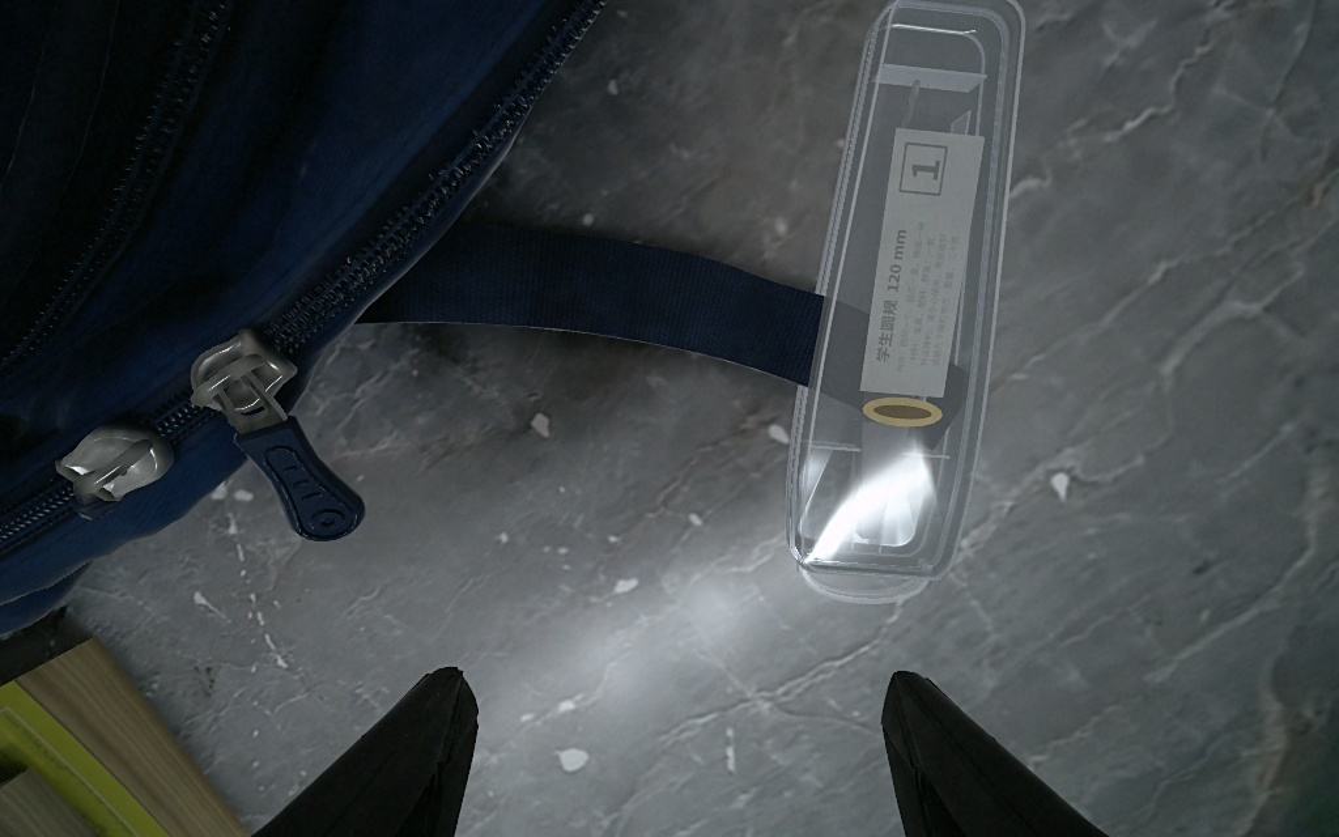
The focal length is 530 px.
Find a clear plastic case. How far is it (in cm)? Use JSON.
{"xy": [914, 160], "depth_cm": 11.6}
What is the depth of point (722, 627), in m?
0.15
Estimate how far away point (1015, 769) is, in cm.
6.7
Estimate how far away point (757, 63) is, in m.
0.13
